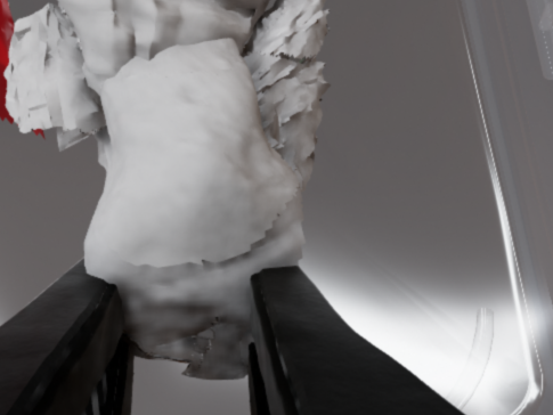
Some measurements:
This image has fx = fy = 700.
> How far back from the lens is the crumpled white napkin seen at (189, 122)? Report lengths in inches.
3.0
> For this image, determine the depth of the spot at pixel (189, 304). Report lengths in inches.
3.5
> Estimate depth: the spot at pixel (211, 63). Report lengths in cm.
7.9
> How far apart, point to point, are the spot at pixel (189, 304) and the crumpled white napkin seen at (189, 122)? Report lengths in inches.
1.0
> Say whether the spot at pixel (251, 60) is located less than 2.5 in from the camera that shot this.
no
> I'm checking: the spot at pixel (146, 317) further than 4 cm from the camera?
yes
